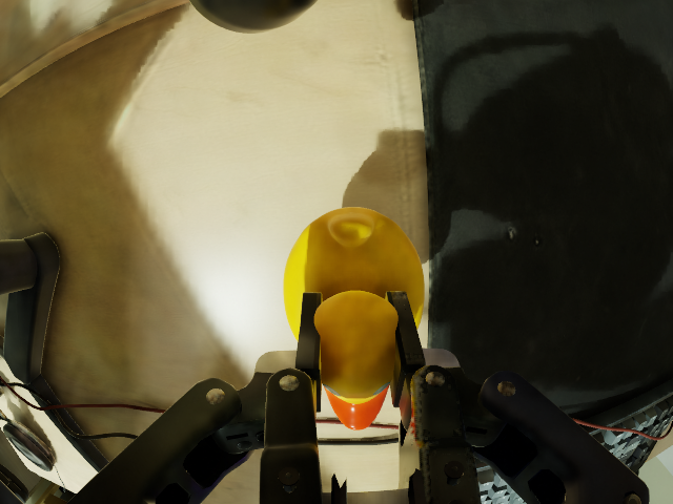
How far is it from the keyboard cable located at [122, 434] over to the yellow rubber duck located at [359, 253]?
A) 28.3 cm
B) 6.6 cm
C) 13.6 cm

A)

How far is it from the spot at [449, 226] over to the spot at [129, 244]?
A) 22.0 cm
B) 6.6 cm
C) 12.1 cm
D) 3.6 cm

A)

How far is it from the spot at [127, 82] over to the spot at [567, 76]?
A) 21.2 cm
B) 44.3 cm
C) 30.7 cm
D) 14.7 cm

C)

